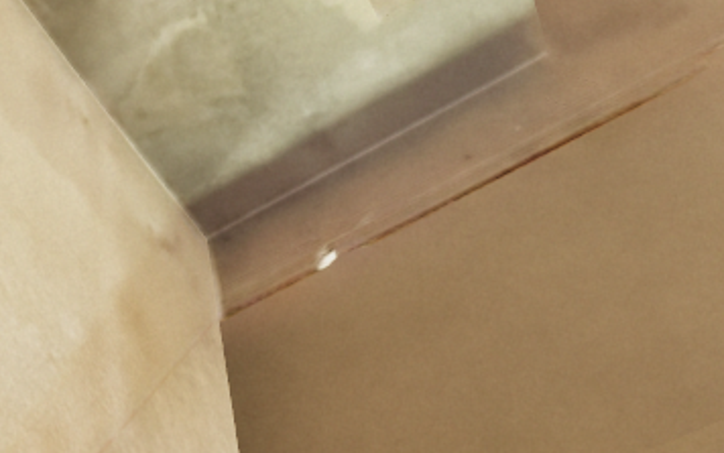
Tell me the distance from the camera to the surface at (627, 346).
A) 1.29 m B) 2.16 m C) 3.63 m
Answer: A
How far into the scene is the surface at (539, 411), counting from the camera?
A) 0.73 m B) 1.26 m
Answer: B
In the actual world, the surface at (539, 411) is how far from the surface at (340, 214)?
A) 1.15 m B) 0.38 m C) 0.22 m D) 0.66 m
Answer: D
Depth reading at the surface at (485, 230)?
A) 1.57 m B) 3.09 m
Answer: A
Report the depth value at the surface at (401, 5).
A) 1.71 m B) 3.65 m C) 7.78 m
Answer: A
